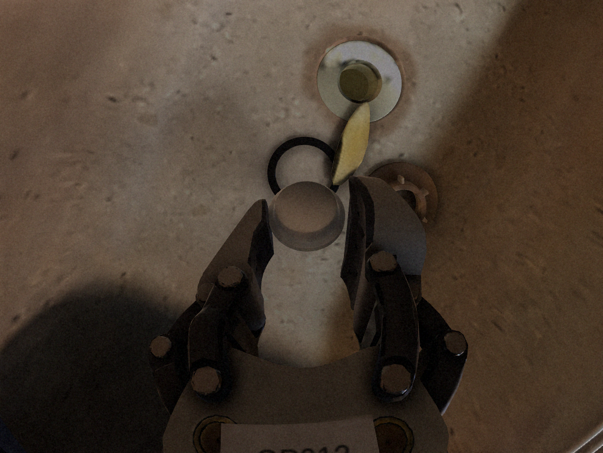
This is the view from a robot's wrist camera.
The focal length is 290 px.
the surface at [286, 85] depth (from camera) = 16.8cm.
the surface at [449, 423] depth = 16.4cm.
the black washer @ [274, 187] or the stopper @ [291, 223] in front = The stopper.
